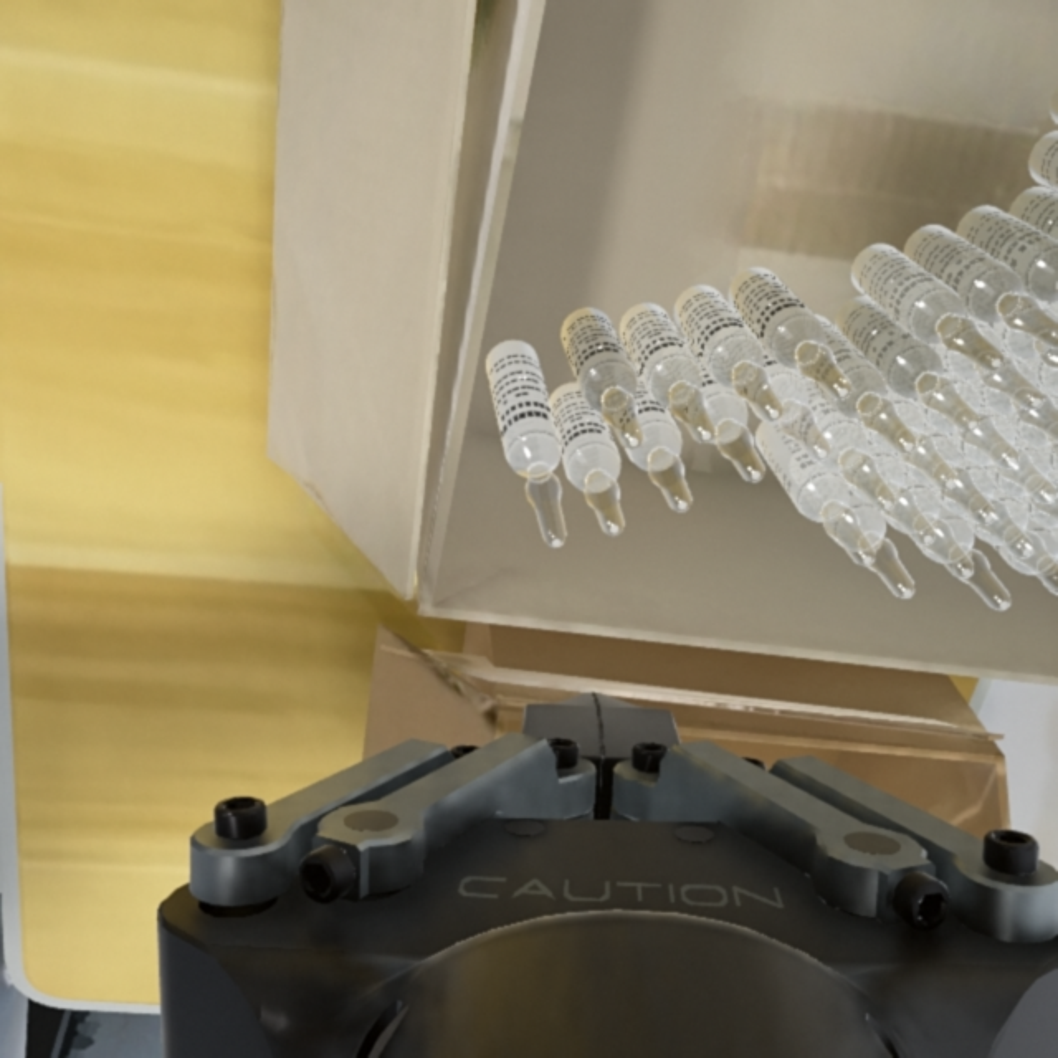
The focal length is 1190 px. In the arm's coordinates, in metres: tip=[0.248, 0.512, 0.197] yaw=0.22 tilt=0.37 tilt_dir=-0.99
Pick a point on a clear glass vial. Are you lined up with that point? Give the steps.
Clear glass vial: at (528, 440)
Going straight down, the gripper lands at: (525, 424)
Error right in the image ≈ 0.001 m
Error up in the image ≈ -0.002 m
Image right, in the arm's axes = (cos(yaw), sin(yaw)) = (cos(0.22), sin(0.22)) = (0.976, 0.218)
Image up, in the arm's axes = (-sin(yaw), cos(yaw)) = (-0.218, 0.976)
Move = error right × image right + error up × image up = 0.001 × (0.976, 0.218) + (-0.002) × (-0.218, 0.976) = (0.001, -0.002) m
Target = tip + move = (0.248, 0.512) + (0.001, -0.002) = (0.249, 0.510) m
Length of the move = √(0.001² + (-0.002)²) = 0.002 m
Lined up (within 0.02 m)? 0.002 < 0.02, so yes
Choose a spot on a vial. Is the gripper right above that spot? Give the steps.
Vial: at (886, 290)
Going straight down, the gripper lands at: (525, 424)
Error right in the image ≈ 0.115 m
Error up in the image ≈ 0.037 m
Image right, in the arm's axes = (cos(yaw), sin(yaw)) = (cos(0.22), sin(0.22)) = (0.976, 0.218)
Image up, in the arm's axes = (-sin(yaw), cos(yaw)) = (-0.218, 0.976)
Move = error right × image right + error up × image up = 0.115 × (0.976, 0.218) + 0.037 × (-0.218, 0.976) = (0.104, 0.061) m
Target = tip + move = (0.248, 0.512) + (0.104, 0.061) = (0.352, 0.573) m
Length of the move = √(0.104² + 0.061²) = 0.121 m
Lined up (within 0.02 m)? 0.121 ≥ 0.02, so no
